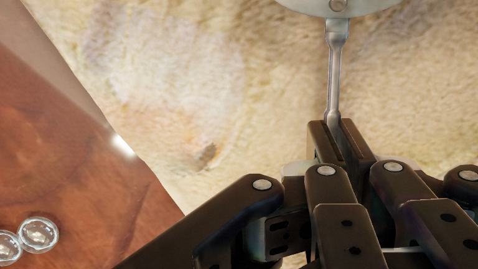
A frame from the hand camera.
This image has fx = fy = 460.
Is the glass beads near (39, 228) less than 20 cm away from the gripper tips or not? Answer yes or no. yes
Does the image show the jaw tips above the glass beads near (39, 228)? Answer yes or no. yes
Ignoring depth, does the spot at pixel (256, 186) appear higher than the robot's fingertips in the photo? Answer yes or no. no
